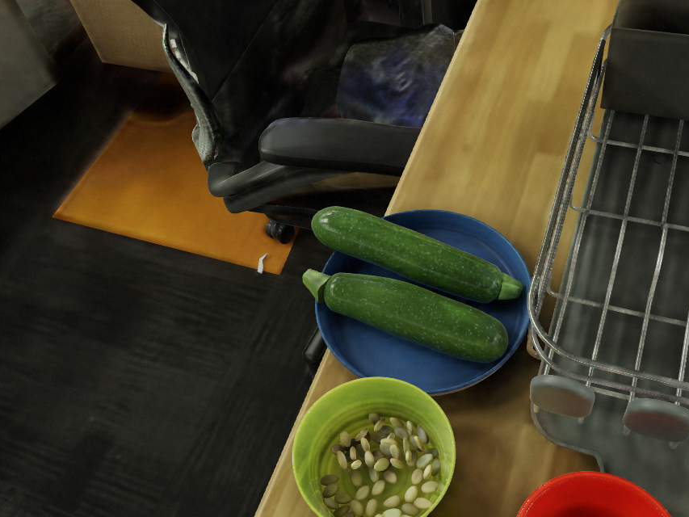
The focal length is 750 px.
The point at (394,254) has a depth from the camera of 64.5cm.
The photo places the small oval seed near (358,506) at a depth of 56.2cm.
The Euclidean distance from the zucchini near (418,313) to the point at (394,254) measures 6.2cm.
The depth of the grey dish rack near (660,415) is 44.2cm.
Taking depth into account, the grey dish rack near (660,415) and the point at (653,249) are 21.8cm apart.
